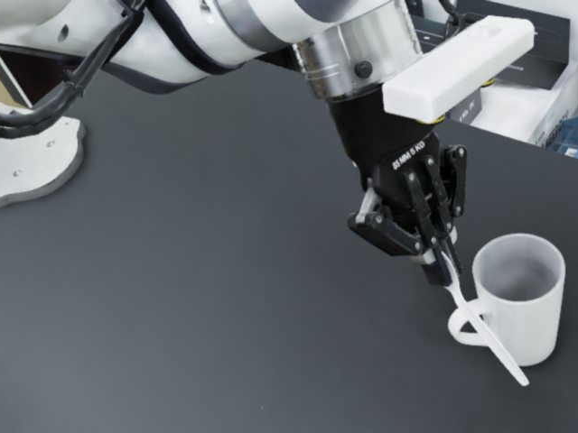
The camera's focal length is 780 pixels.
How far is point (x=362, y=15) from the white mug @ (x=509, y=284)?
My estimate is 15.7 inches.
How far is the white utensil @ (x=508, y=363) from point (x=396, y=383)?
My estimate is 9.1 inches.
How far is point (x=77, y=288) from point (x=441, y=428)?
My estimate is 20.4 inches.
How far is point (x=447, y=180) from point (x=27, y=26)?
My estimate is 15.8 inches.
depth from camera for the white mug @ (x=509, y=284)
Depth: 32.1 inches.
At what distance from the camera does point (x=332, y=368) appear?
The depth is 34.0 inches.
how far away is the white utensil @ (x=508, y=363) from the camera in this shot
Roughly 24.4 inches from the viewpoint.
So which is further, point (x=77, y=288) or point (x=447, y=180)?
Point (x=77, y=288).
